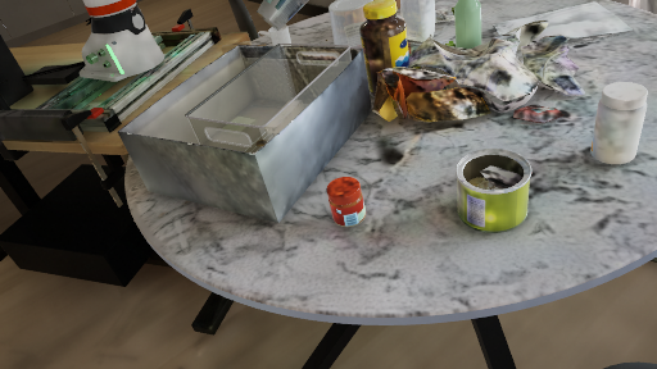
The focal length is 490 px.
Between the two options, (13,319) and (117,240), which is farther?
(13,319)

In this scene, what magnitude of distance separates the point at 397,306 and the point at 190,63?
3.329ft

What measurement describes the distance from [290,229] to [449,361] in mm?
815

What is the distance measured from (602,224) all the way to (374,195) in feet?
0.92

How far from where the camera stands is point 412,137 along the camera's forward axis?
30.38 inches

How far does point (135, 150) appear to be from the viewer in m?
0.73

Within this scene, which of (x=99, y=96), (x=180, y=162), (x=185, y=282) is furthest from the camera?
(x=185, y=282)

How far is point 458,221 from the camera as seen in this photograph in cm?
60.6

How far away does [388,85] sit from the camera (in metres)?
0.76

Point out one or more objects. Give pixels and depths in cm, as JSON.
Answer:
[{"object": "snack bag", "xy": [408, 90], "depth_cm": 80.5}, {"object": "grey storage box", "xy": [307, 155], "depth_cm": 69.9}, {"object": "white bottle", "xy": [612, 137], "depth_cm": 60.7}]

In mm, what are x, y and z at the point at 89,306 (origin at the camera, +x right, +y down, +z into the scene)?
(-827, 423, 1681)

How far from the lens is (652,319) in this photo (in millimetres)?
1246

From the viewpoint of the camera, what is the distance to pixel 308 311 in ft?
1.78

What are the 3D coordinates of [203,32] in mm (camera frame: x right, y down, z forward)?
(-357, -434, 1389)

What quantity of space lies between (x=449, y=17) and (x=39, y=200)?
1.66m

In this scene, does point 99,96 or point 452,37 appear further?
point 99,96

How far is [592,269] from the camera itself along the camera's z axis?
511mm

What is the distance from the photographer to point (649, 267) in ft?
4.50
